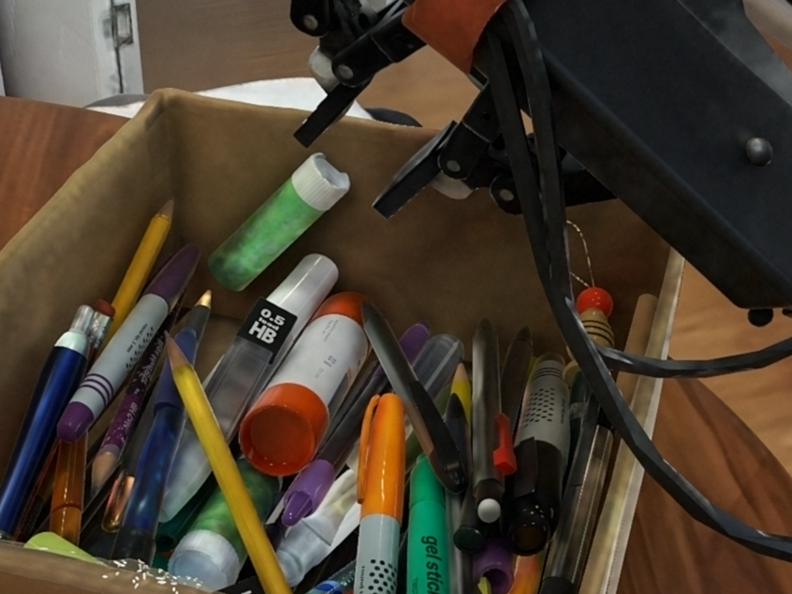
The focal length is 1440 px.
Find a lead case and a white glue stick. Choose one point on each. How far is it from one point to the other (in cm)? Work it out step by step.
Lead case: pixel (235, 380), depth ≈ 47.1 cm
White glue stick: pixel (337, 354), depth ≈ 50.3 cm
Gap in the image plane ≈ 3.3 cm
Depth gap = 50.3 - 47.1 = 3.2 cm
Distance = sqrt(gap in the image plane^2 + depth gap^2) = sqrt(3.3^2 + 3.2^2) = 4.6 cm
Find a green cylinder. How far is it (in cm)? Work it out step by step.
Pixel: (294, 201)
Opposite edges: (239, 262), (334, 168)
Size in pixels = sqrt((334 - 239)^2 + (262 - 168)^2) = 134 px
Physical size ≈ 5.1 cm
Depth = focal length * physical size / size in pixels = 1440 * 5.1 / 134 = 54.8 cm
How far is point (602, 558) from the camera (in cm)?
33.8
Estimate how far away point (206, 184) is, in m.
0.56
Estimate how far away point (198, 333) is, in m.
0.51
